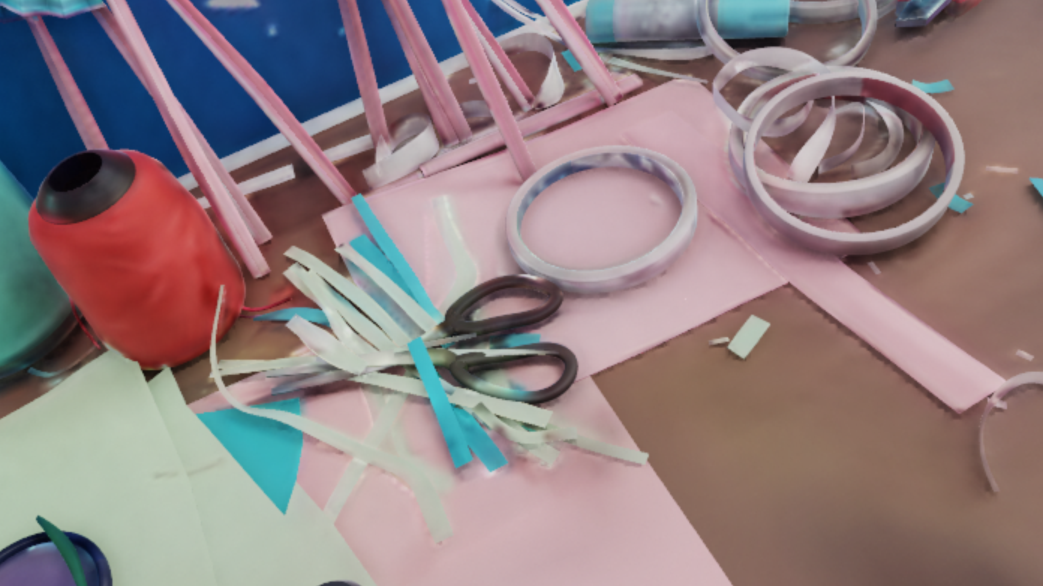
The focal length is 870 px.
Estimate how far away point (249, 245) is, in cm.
43.2
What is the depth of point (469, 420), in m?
0.355
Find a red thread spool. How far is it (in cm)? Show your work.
Position in the image: (119, 276)
Edges: (72, 301), (202, 205)
Span in the image = √((202 − 72)² + (301 − 205)²) = 162 px
Actual span ≈ 7.0 cm
Depth = focal length × actual span ÷ span in the image = 870 × 7.0 ÷ 162 = 37.6 cm
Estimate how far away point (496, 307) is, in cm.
39.1
